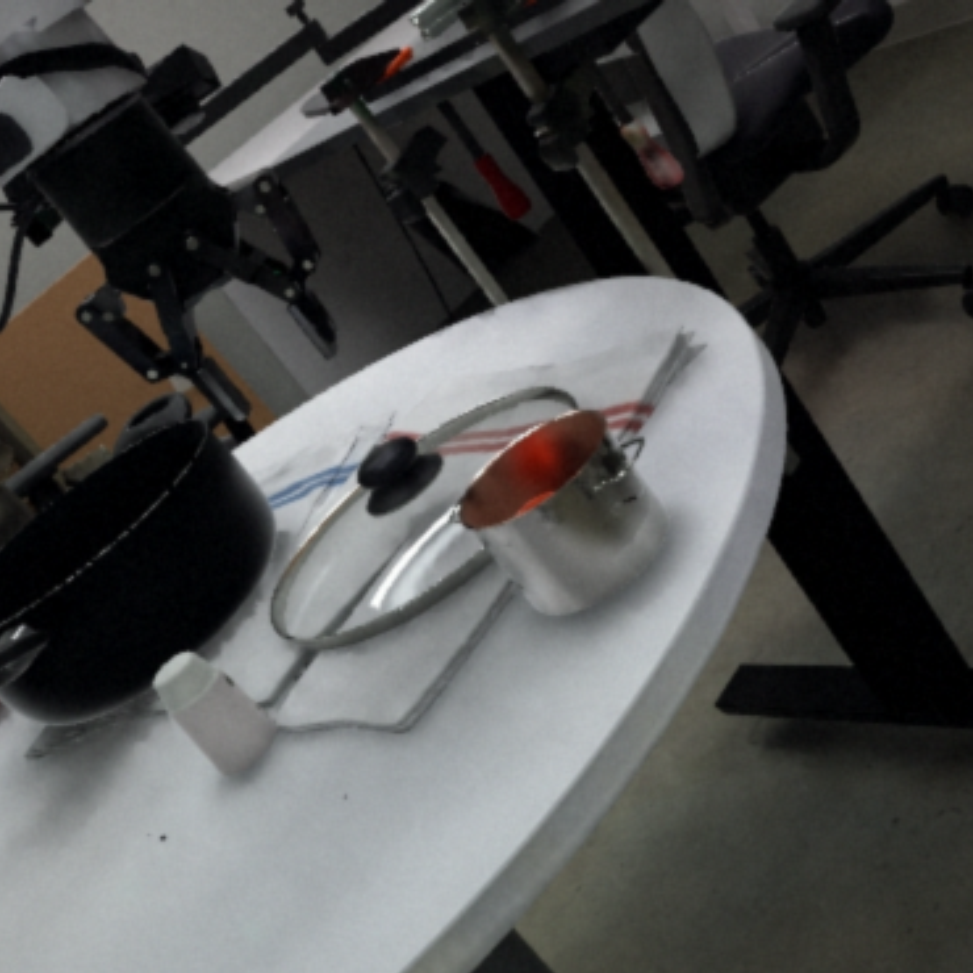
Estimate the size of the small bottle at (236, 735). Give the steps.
True size ≈ 5.0 cm
Edge pixels: (200, 699), (260, 759)
Apparent size = √((260 - 200)² + (759 - 699)²) = 85 px
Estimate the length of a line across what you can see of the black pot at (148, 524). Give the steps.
True size ≈ 23.2 cm
Edge pixels: (0, 701), (238, 460)
Apparent size = √((238 - 0)² + (701 - 460)²) = 339 px
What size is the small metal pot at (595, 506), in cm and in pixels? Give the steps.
True size ≈ 10.1 cm
Edge pixels: (508, 575), (642, 436)
Apparent size = √((642 - 508)² + (575 - 436)²) = 193 px
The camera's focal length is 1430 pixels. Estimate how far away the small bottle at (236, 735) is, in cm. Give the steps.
Depth = focal length · true size / apparent size = 1430 · 5.0 / 85 = 84.1 cm
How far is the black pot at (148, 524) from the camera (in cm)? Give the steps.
Depth = focal length · true size / apparent size = 1430 · 23.2 / 339 = 97.9 cm
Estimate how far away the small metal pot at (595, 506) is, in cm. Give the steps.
Depth = focal length · true size / apparent size = 1430 · 10.1 / 193 = 74.8 cm
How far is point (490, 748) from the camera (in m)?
0.684
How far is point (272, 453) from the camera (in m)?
1.308
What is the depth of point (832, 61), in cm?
210.9
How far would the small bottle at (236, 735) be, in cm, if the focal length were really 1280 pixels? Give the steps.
Depth = focal length · true size / apparent size = 1280 · 5.0 / 85 = 75.3 cm
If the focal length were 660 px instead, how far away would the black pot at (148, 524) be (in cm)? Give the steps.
Depth = focal length · true size / apparent size = 660 · 23.2 / 339 = 45.2 cm
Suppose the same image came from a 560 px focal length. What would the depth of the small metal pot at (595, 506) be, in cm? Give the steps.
Depth = focal length · true size / apparent size = 560 · 10.1 / 193 = 29.3 cm
